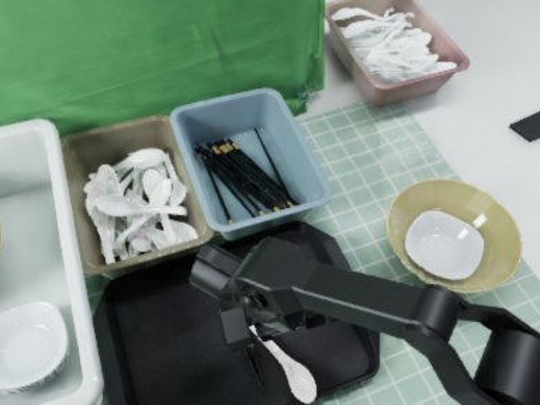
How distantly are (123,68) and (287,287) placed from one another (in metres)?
0.567

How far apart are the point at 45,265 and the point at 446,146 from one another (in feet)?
2.672

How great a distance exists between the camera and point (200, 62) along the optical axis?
0.942 m

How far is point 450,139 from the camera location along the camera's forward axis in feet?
3.564

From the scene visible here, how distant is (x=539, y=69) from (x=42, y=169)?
111.9cm

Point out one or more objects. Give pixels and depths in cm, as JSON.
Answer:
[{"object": "white spoon", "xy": [304, 391], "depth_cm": 76.8}, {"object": "white square bowl", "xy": [454, 246], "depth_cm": 91.7}, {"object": "yellow bowl", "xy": [473, 213], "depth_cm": 92.3}, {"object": "blue box", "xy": [207, 124], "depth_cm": 102.7}]

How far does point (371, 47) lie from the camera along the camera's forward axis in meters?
1.157

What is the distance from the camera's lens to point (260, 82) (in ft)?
3.407

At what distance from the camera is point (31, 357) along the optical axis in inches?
30.07

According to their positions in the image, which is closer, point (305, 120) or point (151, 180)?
point (151, 180)

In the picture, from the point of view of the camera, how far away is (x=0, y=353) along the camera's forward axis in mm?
762

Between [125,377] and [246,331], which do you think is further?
[125,377]

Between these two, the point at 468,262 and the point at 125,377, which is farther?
the point at 468,262

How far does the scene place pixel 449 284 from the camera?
2.802ft

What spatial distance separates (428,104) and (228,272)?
736mm

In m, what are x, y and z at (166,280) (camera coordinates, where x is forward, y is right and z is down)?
(0.878, -0.179, 0.135)

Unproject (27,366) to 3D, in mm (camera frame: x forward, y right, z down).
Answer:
(756, -364, 246)

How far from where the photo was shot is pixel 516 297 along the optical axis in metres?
0.886
